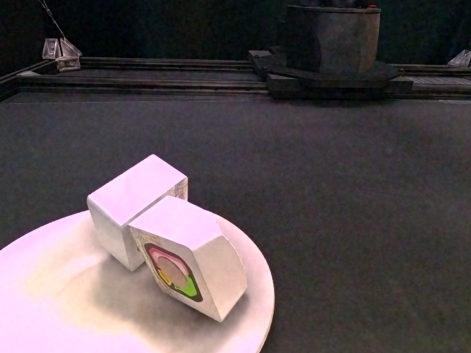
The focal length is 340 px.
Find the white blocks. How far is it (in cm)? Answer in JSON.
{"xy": [192, 249], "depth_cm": 10.9}
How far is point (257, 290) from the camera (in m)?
0.14
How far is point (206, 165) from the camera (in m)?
0.27
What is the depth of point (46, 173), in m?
0.25
